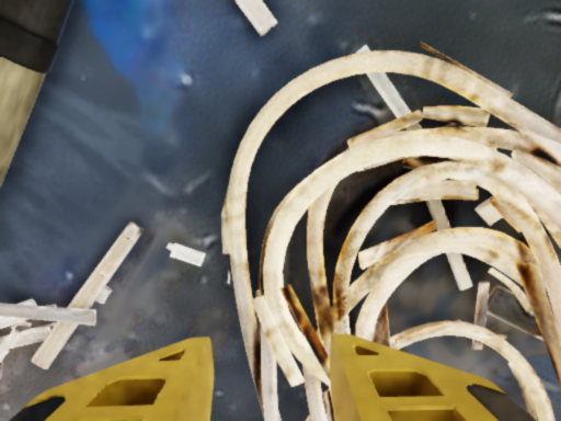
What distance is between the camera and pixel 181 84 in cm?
17.7

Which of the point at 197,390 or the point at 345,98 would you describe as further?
the point at 345,98

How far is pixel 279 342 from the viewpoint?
0.479ft

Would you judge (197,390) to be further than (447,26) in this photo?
No

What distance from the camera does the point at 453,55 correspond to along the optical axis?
17.3 cm

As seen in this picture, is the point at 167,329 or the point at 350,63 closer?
the point at 350,63

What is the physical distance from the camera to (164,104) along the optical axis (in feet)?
0.587

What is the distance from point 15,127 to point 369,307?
0.177 m

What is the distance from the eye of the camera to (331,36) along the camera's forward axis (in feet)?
0.563

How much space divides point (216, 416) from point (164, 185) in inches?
5.64

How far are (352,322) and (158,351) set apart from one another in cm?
14.7

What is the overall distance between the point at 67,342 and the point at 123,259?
66mm

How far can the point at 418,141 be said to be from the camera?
0.132 metres

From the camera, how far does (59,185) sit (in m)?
0.188

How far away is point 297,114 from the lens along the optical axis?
0.590ft

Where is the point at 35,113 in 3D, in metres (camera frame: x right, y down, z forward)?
(-0.121, -0.048, 0.180)

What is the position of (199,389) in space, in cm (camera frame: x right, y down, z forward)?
(-1.7, 3.8, 7.7)
